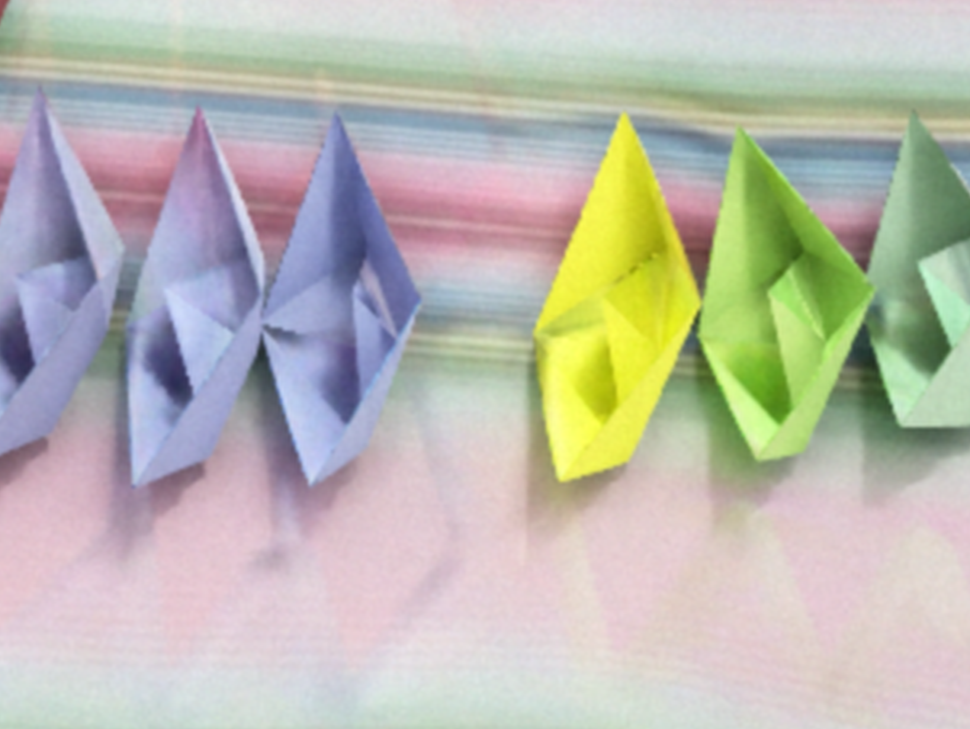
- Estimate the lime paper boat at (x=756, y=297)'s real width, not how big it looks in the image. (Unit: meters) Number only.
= 0.034
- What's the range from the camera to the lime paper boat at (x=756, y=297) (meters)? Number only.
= 0.677
